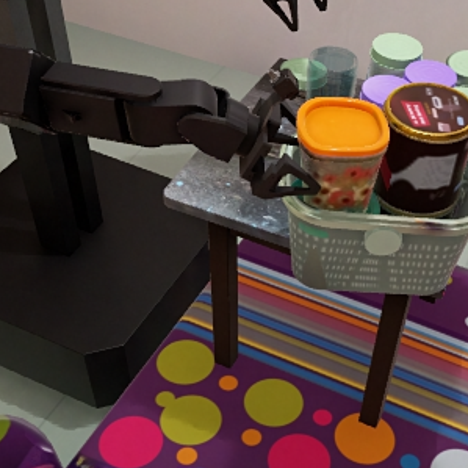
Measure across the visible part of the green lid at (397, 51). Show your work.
Physical size ~ 9.5 cm
Opposite edges: (370, 51), (422, 51)
Size in pixels = 422 - 370 = 52 px
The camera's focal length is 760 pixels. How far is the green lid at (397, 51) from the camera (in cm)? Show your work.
Distance = focal length * physical size / size in pixels = 760 * 9.5 / 52 = 138.8 cm
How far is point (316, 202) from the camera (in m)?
1.039
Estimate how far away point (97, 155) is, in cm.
208.8
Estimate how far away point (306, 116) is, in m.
1.014
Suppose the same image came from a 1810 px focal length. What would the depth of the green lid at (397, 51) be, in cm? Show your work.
Distance = focal length * physical size / size in pixels = 1810 * 9.5 / 52 = 330.7 cm
